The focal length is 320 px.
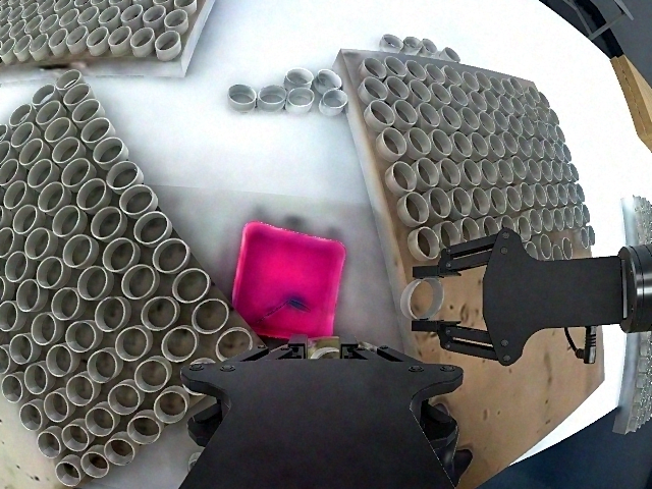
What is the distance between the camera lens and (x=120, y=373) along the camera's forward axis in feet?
0.79

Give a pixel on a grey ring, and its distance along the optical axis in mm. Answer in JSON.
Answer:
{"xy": [436, 288], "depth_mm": 241}

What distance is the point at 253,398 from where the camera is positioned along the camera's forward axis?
7.4cm

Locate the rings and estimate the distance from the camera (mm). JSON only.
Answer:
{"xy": [78, 109], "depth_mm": 251}

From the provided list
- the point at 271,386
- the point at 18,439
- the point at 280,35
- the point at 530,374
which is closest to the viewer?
the point at 271,386

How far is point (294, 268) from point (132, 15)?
1.266 ft

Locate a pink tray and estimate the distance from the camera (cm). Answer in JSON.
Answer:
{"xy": [270, 257], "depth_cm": 32.7}

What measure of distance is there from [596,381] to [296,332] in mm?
538

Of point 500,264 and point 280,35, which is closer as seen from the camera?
point 500,264

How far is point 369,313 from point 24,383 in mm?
371

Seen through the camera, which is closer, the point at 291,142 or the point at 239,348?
the point at 239,348

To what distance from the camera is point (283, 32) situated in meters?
0.38

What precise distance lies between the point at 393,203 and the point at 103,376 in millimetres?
339

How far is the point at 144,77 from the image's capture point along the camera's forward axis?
322 mm

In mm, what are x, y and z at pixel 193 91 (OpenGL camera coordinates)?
(-160, 184, -336)

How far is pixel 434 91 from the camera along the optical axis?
37.9cm

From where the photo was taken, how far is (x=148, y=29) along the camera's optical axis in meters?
0.28

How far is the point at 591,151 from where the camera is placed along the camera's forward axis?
55.8 cm

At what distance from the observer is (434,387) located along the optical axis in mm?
81

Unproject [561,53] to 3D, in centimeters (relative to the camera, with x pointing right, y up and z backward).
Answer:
(66.3, 53.7, -62.6)
